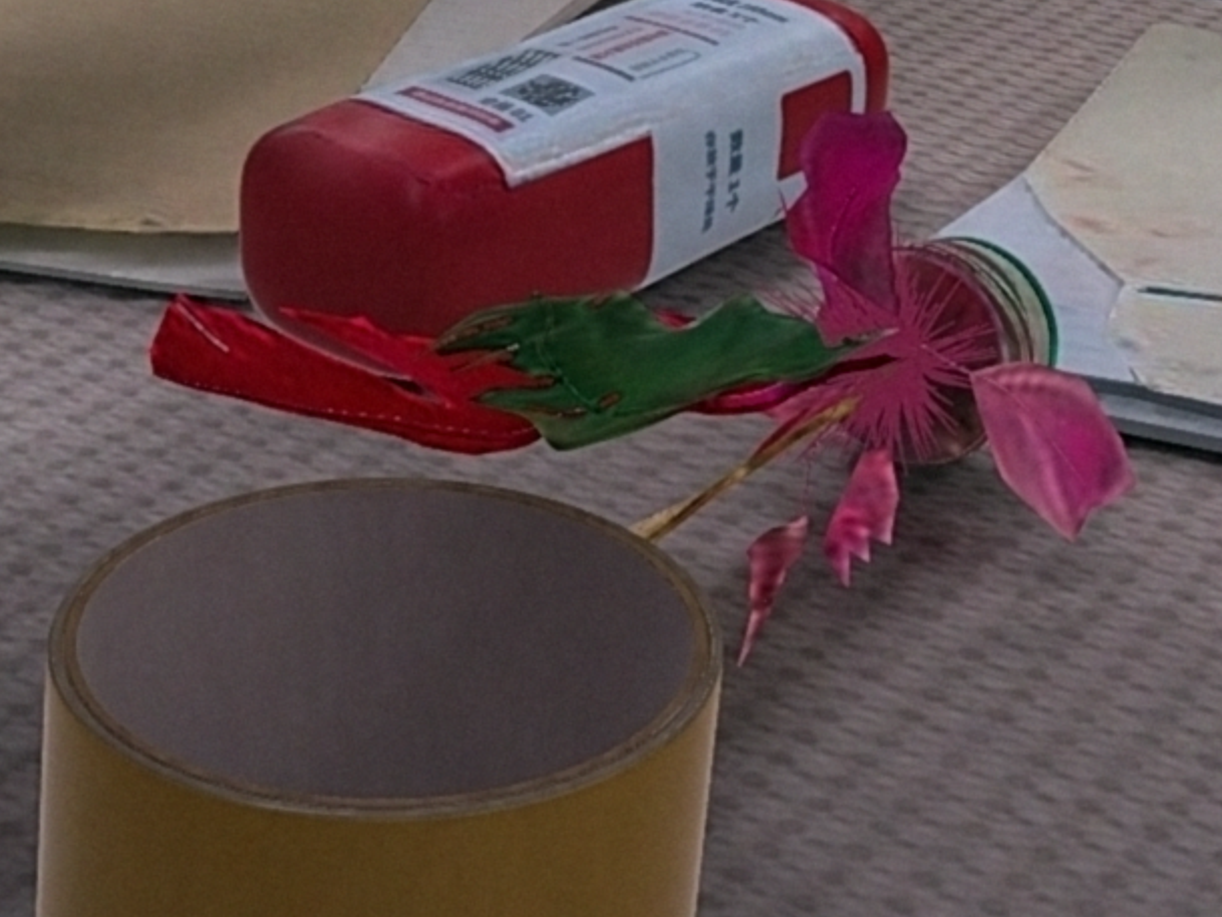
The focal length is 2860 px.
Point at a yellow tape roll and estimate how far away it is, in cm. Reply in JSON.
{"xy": [476, 789], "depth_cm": 40.2}
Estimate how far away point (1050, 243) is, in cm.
59.5
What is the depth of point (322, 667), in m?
0.399
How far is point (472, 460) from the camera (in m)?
0.518
